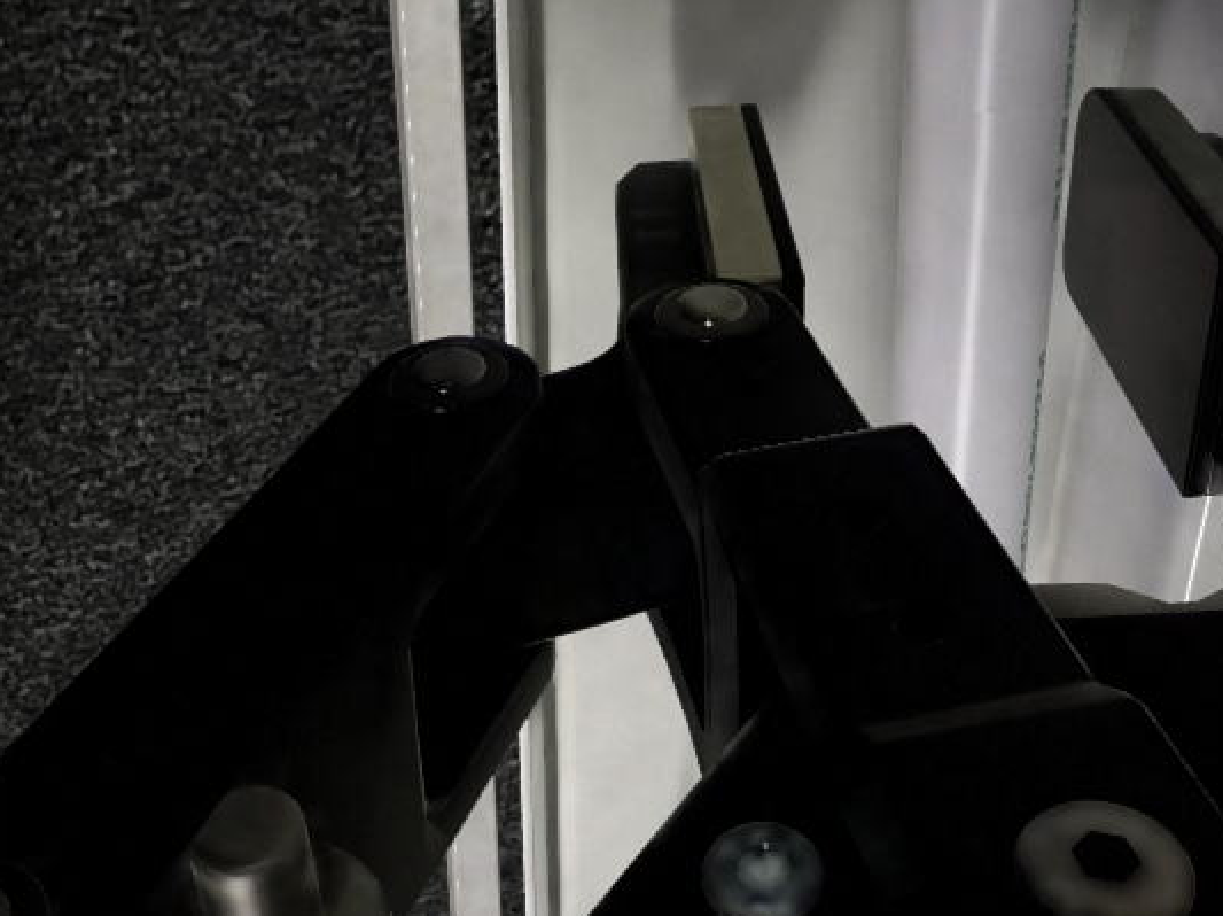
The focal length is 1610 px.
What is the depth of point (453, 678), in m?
0.111
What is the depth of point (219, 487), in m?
0.929
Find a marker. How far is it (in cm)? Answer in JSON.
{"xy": [1001, 86], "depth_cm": 16.1}
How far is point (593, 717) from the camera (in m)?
0.203
